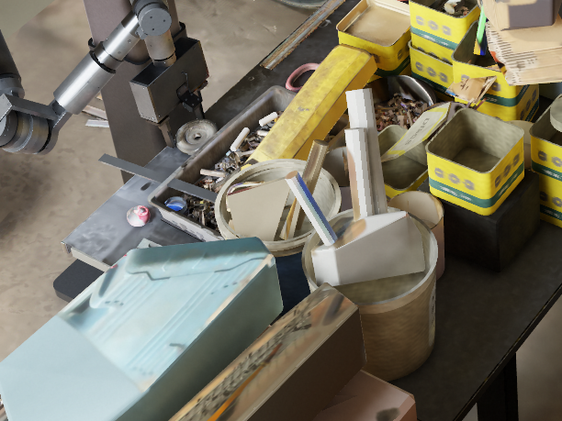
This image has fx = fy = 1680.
In the real world, how wide is the tin @ (x=467, y=160) in m? Answer in JSON.

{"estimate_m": 0.17}

Find the real distance, not the image one, between the black box @ (x=470, y=228) and the bucket @ (x=400, y=298). Report lengths in m. Answer in JSON.

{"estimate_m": 0.29}

